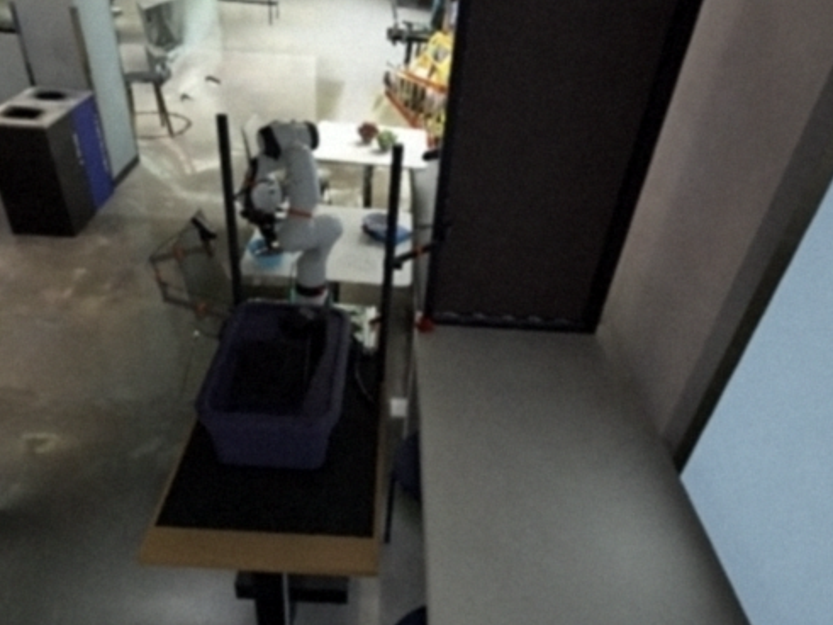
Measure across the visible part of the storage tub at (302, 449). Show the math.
Physical size ≈ 32.1 cm
Edge pixels: (213, 444), (327, 446)
Size in pixels = sqrt((327 - 213)^2 + (446 - 444)^2) = 114 px
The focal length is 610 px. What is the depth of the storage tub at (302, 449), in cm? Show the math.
Depth = focal length * physical size / size in pixels = 610 * 32.1 / 114 = 171.8 cm
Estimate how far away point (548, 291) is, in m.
2.232
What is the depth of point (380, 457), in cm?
188.3
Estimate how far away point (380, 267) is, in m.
2.792
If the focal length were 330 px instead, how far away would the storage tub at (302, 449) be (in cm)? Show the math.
Depth = focal length * physical size / size in pixels = 330 * 32.1 / 114 = 92.9 cm
